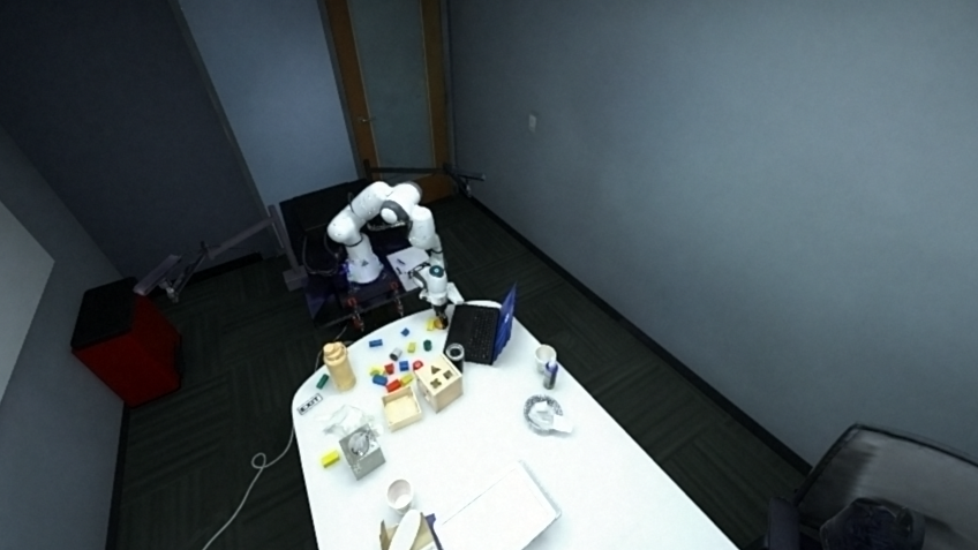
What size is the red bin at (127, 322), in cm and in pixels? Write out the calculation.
True size ≈ 77.7 cm
Edges: (85, 291), (166, 395)
Apparent size = sqrt((166 - 85)^2 + (395 - 291)^2) = 132 px
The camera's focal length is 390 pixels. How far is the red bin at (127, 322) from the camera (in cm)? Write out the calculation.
Distance from the camera = focal length * true size / apparent size = 390 * 77.7 / 132 = 229.6 cm
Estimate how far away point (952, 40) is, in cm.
112.9
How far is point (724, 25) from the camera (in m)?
1.591
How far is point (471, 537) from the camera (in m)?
1.175
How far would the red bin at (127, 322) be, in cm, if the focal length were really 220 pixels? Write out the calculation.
Distance from the camera = focal length * true size / apparent size = 220 * 77.7 / 132 = 129.5 cm
